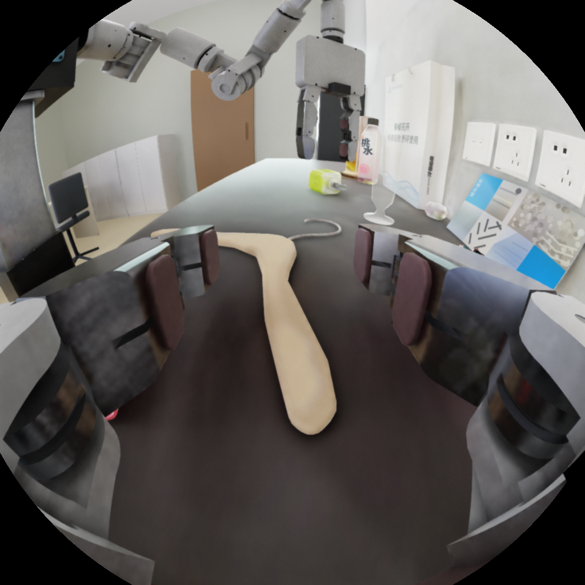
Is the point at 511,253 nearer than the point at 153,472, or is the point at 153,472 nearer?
the point at 153,472

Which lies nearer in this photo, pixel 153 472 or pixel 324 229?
pixel 153 472

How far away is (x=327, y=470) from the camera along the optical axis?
8.5cm

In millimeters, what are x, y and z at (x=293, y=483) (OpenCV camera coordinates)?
(1, 87, 80)

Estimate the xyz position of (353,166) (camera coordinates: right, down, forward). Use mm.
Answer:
(213, -438, 698)

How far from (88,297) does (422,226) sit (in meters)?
0.435

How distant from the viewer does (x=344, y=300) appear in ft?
0.609

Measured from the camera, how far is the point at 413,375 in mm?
127

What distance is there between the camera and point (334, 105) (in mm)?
1034

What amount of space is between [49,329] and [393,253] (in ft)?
0.416

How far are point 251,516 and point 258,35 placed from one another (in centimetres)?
75.8

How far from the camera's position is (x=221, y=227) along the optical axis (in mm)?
312

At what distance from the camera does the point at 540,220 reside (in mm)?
162

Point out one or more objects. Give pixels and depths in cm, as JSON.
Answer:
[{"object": "green square bottle", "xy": [321, 184], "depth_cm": 45.6}, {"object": "clear stemmed glass", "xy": [381, 186], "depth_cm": 30.7}]

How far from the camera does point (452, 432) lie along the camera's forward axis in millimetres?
92

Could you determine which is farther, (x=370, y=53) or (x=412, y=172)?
(x=370, y=53)

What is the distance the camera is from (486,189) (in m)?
0.269

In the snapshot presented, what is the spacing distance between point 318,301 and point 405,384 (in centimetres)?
9.4
